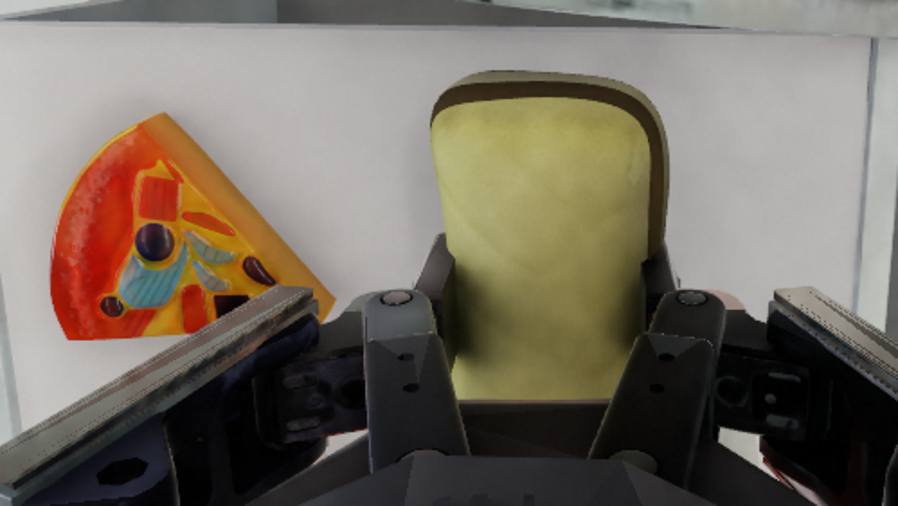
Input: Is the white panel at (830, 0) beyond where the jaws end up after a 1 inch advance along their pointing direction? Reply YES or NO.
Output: NO
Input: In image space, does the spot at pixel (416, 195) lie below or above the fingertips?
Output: above
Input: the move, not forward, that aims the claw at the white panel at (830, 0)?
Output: right: 2.5 inches, up: 2.4 inches
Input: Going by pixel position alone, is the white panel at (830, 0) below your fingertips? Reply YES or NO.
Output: NO
